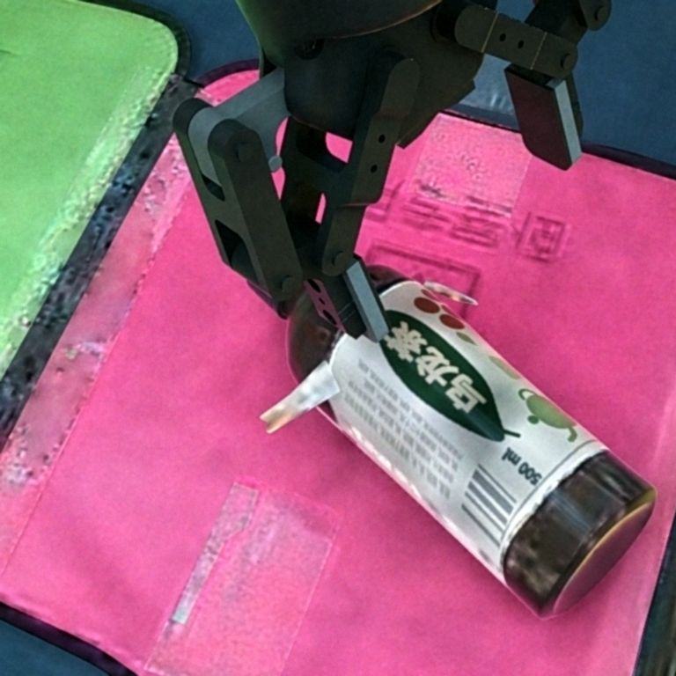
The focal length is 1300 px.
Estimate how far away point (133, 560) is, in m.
0.533
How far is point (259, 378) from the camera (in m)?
0.569
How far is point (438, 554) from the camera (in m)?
0.528
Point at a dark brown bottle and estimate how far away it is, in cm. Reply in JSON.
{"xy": [444, 379], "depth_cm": 49.0}
